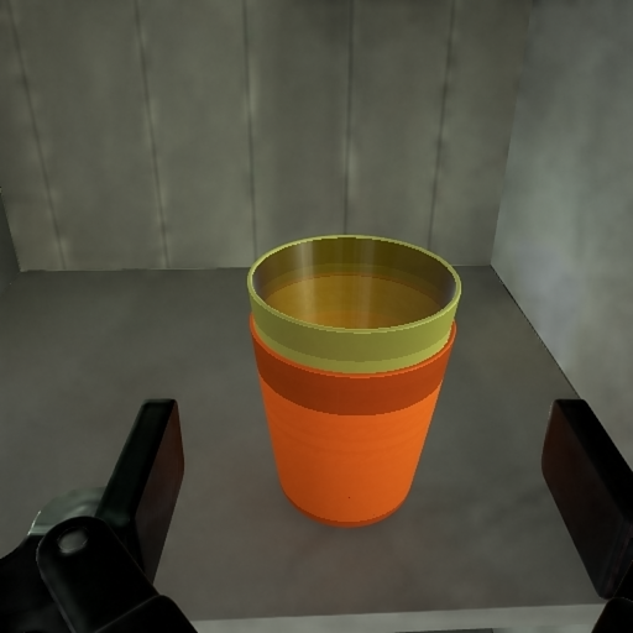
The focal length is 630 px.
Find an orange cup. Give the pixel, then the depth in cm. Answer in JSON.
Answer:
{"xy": [323, 429], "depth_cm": 22.1}

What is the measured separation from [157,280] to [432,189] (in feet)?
0.67

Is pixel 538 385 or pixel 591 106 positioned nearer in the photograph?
pixel 591 106

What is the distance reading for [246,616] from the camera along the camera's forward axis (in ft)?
0.73

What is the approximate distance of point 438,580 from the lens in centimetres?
23.7

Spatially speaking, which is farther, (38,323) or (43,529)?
(38,323)

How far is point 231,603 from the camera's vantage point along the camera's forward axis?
22.8 centimetres

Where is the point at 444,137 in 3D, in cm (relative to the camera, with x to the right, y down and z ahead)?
(8.7, -12.1, 42.7)

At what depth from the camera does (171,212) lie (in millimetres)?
443

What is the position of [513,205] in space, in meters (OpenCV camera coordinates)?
(0.133, -0.075, 0.427)

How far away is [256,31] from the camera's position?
0.39m

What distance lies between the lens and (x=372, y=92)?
0.41m

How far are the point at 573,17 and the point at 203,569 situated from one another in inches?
12.81

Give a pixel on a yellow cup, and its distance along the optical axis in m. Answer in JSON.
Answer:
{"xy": [413, 291], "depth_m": 0.257}

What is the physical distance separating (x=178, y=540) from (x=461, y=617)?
112 mm

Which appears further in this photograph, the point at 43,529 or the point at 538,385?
the point at 538,385

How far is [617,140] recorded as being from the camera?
0.29 meters

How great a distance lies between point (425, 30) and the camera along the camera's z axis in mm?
393

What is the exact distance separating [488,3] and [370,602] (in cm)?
34.7
